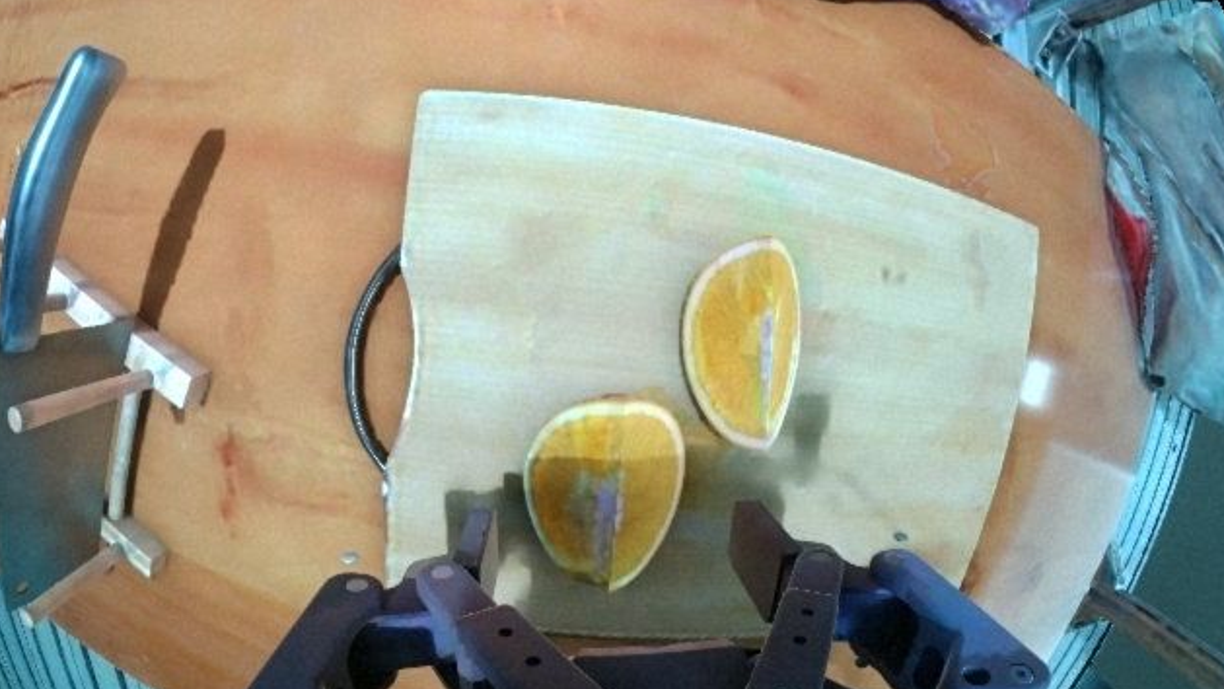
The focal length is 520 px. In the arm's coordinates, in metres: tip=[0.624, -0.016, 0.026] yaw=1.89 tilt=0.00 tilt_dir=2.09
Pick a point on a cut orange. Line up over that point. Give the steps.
Cut orange: at (629, 497)
Going straight down, the gripper lands at: (610, 504)
Error right in the picture ≈ 0.008 m
Error up in the picture ≈ 0.001 m
Picture right, in the arm's axes = (cos(yaw), sin(yaw)) = (cos(1.89), sin(1.89)) = (-0.314, 0.949)
Picture up, in the arm's axes = (-sin(yaw), cos(yaw)) = (-0.949, -0.314)
Move = error right · picture right + error up · picture up = 0.008 · (-0.314, 0.949) + 0.001 · (-0.949, -0.314) = (-0.003, 0.007) m
Target = tip + move = (0.624, -0.016) + (-0.003, 0.007) = (0.621, -0.009) m
Length of the move = √((-0.003)² + 0.007²) = 0.008 m
Lined up before moving (within 0.02 m)? 0.008 < 0.02, so yes
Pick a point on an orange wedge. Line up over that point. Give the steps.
Orange wedge: at (750, 380)
Going straight down, the gripper lands at: (610, 504)
Error right in the picture ≈ 0.050 m
Error up in the picture ≈ 0.041 m
Picture right, in the arm's axes = (cos(yaw), sin(yaw)) = (cos(1.89), sin(1.89)) = (-0.314, 0.949)
Picture up, in the arm's axes = (-sin(yaw), cos(yaw)) = (-0.949, -0.314)
Move = error right · picture right + error up · picture up = 0.050 · (-0.314, 0.949) + 0.041 · (-0.949, -0.314) = (-0.055, 0.035) m
Target = tip + move = (0.624, -0.016) + (-0.055, 0.035) = (0.569, 0.019) m
Length of the move = √((-0.055)² + 0.035²) = 0.065 m
Lined up before moving (within 0.02 m)? 0.065 ≥ 0.02, so no
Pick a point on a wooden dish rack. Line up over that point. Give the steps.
Wooden dish rack: at (160, 357)
Going straight down, the gripper lands at: (610, 504)
Error right in the picture ≈ -0.211 m
Error up in the picture ≈ 0.044 m
Picture right, in the arm's axes = (cos(yaw), sin(yaw)) = (cos(1.89), sin(1.89)) = (-0.314, 0.949)
Picture up, in the arm's axes = (-sin(yaw), cos(yaw)) = (-0.949, -0.314)
Move = error right · picture right + error up · picture up = -0.211 · (-0.314, 0.949) + 0.044 · (-0.949, -0.314) = (0.024, -0.214) m
Target = tip + move = (0.624, -0.016) + (0.024, -0.214) = (0.648, -0.230) m
Length of the move = √(0.024² + (-0.214)²) = 0.215 m
Lined up before moving (within 0.02 m)? 0.215 ≥ 0.02, so no
